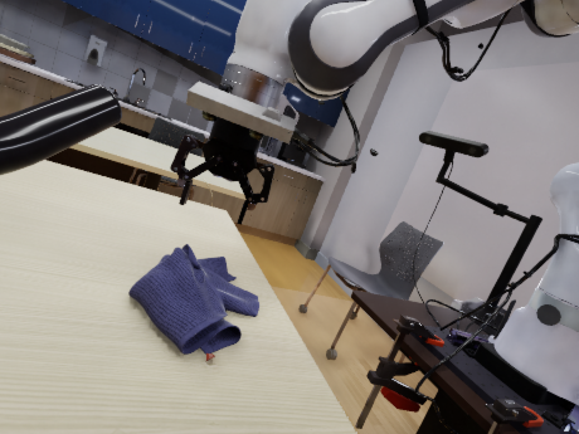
- What's the distance from my viewpoint to the point at (336, 58)?
- approximately 371 millimetres
- Give an estimate of the distance between the purple cloth at (173, 302) and the point at (432, 137).
- approximately 762 millimetres
- is the point at (426, 360) more distant from the lens than the point at (96, 330)
(Y/N)
- Y
